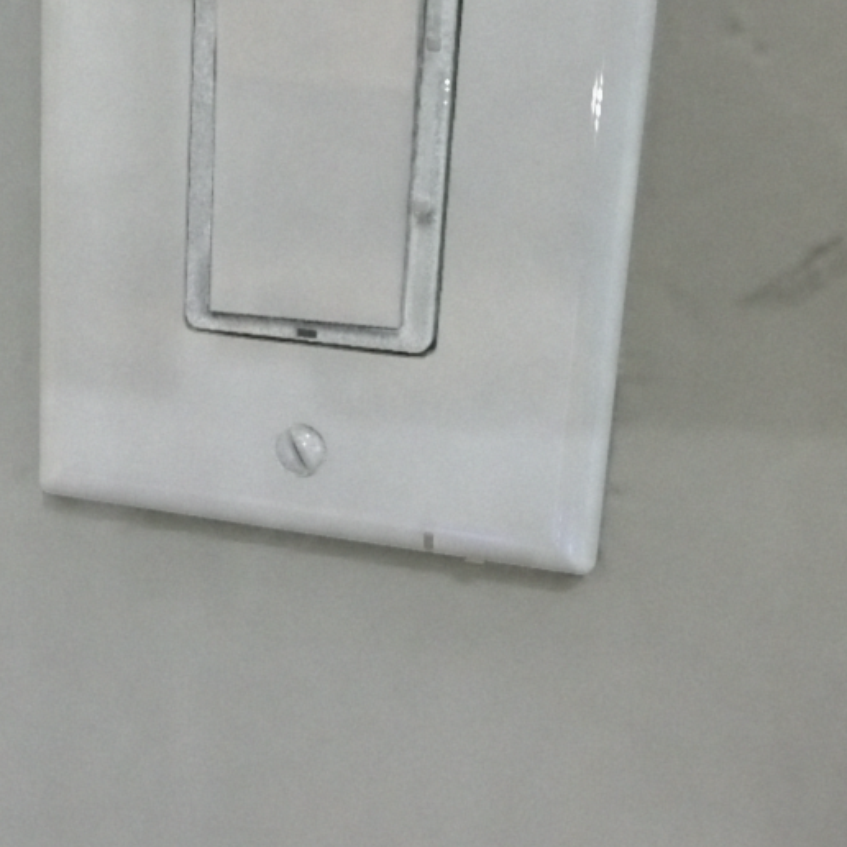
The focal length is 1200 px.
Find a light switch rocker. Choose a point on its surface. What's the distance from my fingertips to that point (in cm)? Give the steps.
Where the fingertips would meet: pixel (383, 647), depth ≈ 7.6 cm
Light switch rocker: pixel (353, 91), depth ≈ 14.8 cm
Ahead = object depth - fingertip depth = 14.8 - 7.6 = 7.2 cm
Right of the fingertips ≈ 0.0 cm
Down from the fingertips ≈ -4.7 cm
Straight-line distance = sqrt(ahead^2 + right^2 + down^2) = sqrt(7.2^2 + 0.0^2 + (-4.7)^2) = 8.6 cm
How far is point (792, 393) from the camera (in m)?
0.151
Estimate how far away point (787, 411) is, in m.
0.152
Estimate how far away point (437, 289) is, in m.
0.154
